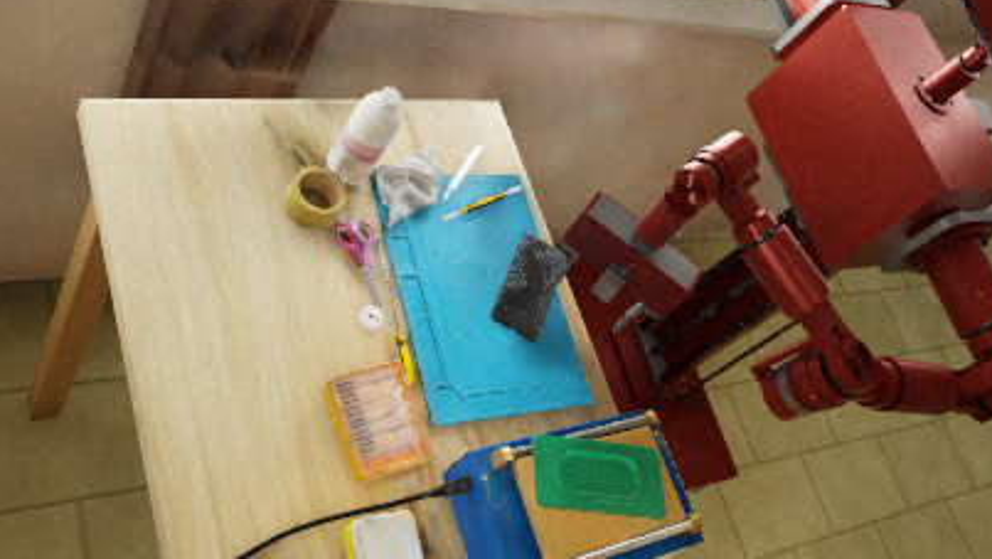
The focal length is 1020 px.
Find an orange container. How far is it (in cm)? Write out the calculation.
Pixel: (358, 407)
Edge pixels: (360, 369), (396, 469)
Span in pixels = sqrt((396 - 360)^2 + (469 - 369)^2) = 106 px
True span: about 12.2 cm
Distance from the camera = focal length * true span / span in pixels = 1020 * 12.2 / 106 = 117.4 cm
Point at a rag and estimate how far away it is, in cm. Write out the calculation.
Pixel: (404, 195)
Edge pixels: (398, 160), (419, 206)
Span in pixels = sqrt((419 - 398)^2 + (206 - 160)^2) = 51 px
True span: about 7.0 cm
Distance from the camera = focal length * true span / span in pixels = 1020 * 7.0 / 51 = 140.0 cm
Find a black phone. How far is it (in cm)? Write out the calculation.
Pixel: (520, 296)
Edge pixels: (507, 278), (553, 296)
Span in pixels = sqrt((553 - 507)^2 + (296 - 278)^2) = 49 px
True span: about 7.1 cm
Distance from the camera = focal length * true span / span in pixels = 1020 * 7.1 / 49 = 147.8 cm
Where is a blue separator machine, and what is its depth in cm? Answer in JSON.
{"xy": [481, 476], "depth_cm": 111.5}
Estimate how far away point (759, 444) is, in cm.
260.7
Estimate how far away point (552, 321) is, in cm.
139.2
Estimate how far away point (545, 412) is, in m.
1.31
